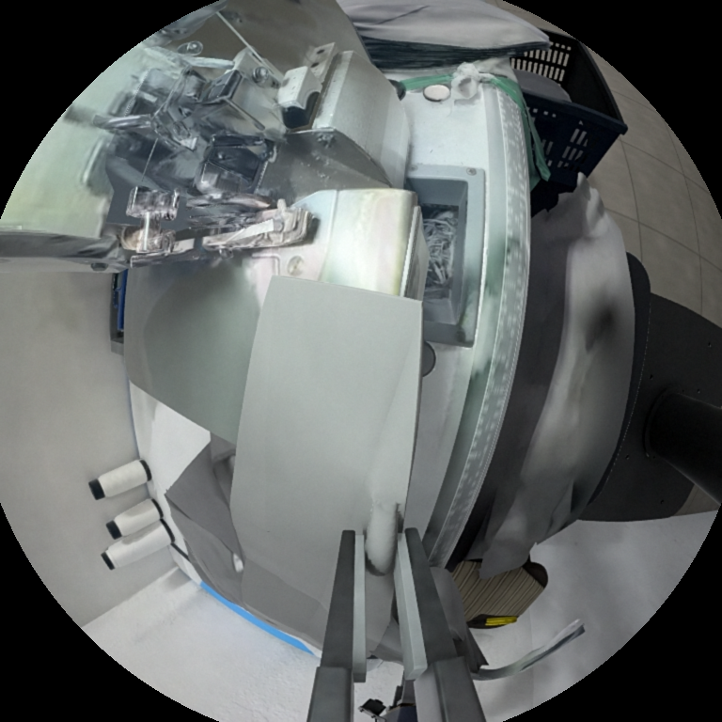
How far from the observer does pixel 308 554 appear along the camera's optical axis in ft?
0.395

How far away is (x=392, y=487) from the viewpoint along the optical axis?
7.7cm

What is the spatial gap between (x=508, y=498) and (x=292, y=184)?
0.408m

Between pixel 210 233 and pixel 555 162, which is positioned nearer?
pixel 210 233

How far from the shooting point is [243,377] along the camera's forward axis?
110 mm

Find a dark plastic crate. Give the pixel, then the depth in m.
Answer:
(566, 175), 0.424 m

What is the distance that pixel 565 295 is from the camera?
249 millimetres

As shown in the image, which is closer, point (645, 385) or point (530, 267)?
point (530, 267)

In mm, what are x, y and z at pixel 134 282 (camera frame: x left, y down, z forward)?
(171, -59, 145)

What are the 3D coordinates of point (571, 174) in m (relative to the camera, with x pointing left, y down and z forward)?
(-0.537, -0.477, 0.410)

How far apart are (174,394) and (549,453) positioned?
0.397 meters

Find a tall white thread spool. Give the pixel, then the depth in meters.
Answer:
(147, 537), 0.327 meters

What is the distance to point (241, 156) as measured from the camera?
7.6 centimetres

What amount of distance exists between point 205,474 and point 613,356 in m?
0.545

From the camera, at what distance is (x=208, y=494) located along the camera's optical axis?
0.288m

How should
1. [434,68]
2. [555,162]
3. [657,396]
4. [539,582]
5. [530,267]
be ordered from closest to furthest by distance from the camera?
[434,68] → [530,267] → [539,582] → [657,396] → [555,162]

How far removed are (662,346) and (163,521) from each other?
1168 millimetres

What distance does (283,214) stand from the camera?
0.086m

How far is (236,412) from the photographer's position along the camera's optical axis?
114 millimetres
